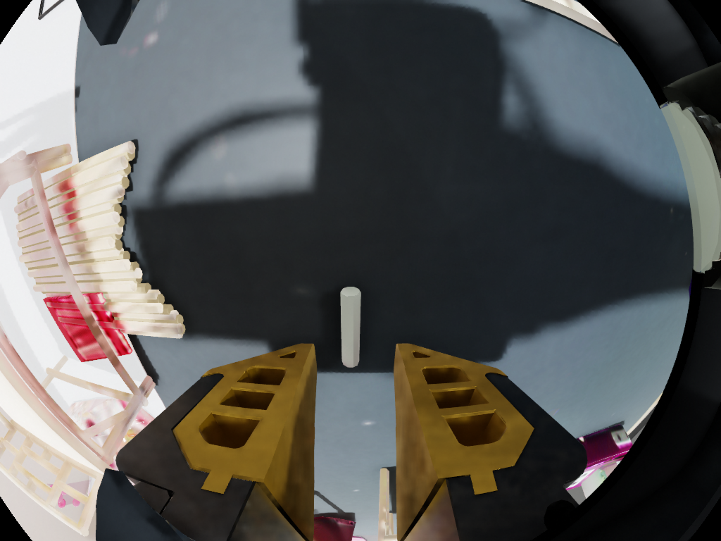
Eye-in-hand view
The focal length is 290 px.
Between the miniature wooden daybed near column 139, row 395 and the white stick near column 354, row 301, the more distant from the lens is the miniature wooden daybed.
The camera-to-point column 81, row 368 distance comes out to 13.9 cm.
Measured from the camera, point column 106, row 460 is 8.2 cm away.
